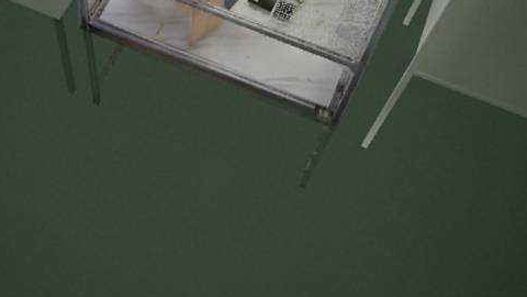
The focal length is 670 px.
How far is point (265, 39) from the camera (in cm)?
299.9
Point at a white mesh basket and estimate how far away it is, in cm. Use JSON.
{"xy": [357, 43], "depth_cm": 266.3}
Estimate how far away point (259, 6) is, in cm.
306.4
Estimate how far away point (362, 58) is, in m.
2.432
